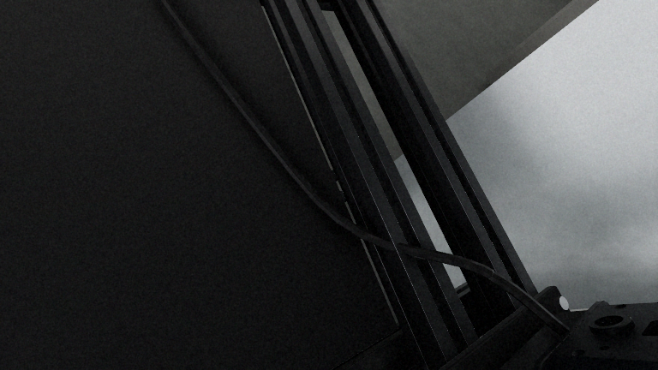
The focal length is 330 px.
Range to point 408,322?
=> About 20 cm
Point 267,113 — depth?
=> About 23 cm
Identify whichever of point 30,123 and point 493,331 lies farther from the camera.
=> Point 493,331
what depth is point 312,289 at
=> About 19 cm
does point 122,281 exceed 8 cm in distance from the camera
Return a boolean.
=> True
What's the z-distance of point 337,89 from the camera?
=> About 24 cm
